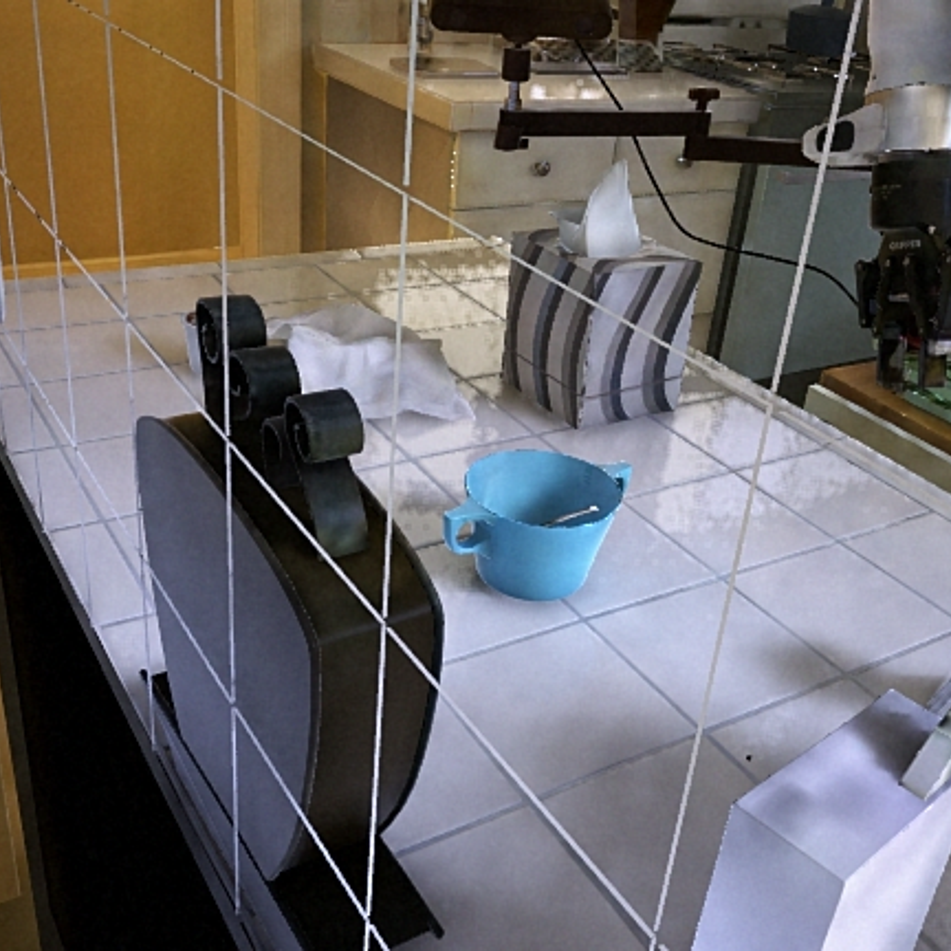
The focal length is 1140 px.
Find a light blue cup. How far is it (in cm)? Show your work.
Position in the image: (553, 478)
Endpoints: (464, 481), (600, 545)
Size in the image = √((600 - 464)² + (545 - 481)²) = 150 px
Real size ≈ 9.2 cm
Depth = focal length × real size / size in the image = 1140 × 9.2 / 150 = 69.9 cm
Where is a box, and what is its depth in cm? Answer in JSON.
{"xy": [817, 859], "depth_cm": 31.0}
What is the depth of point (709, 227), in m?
2.647
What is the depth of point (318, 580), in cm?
38.1
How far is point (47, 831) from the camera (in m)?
1.297
